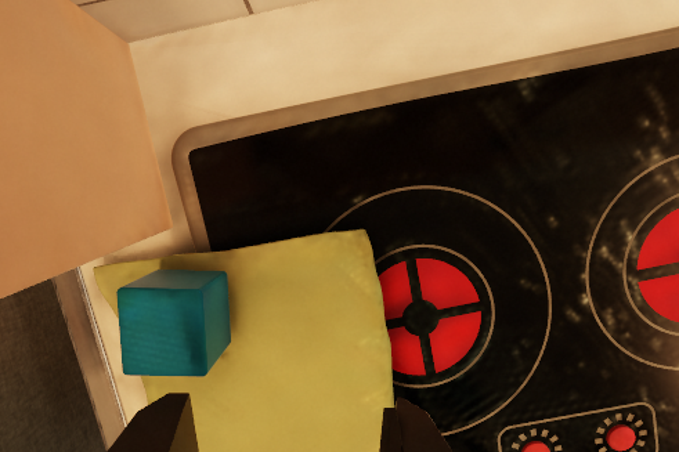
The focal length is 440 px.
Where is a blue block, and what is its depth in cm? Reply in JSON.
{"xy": [188, 313], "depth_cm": 14.2}
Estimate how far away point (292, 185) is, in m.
0.173
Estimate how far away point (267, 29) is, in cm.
16.7
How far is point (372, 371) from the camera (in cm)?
17.8
